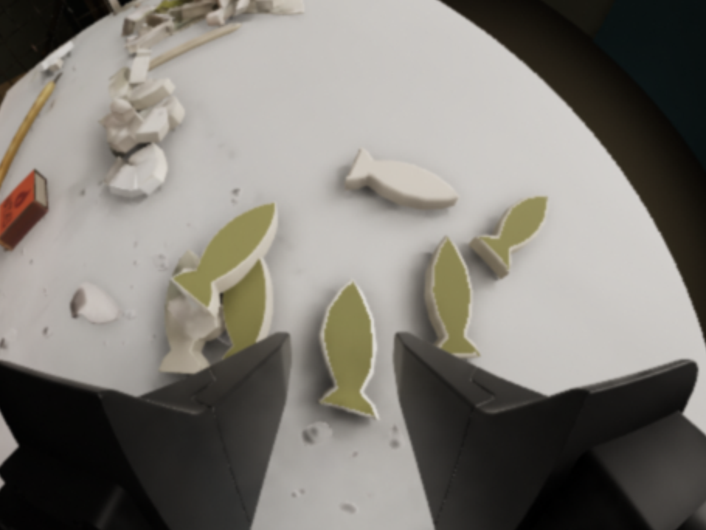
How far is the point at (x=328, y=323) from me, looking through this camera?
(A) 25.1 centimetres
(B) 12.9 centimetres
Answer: (B) 12.9 centimetres
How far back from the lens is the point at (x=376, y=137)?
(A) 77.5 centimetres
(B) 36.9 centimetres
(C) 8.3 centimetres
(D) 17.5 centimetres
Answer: (D) 17.5 centimetres
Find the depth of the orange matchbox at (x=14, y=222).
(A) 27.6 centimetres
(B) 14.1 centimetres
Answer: (B) 14.1 centimetres
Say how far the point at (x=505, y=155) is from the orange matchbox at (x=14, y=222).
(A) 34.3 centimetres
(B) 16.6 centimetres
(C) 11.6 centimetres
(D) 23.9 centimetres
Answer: (A) 34.3 centimetres
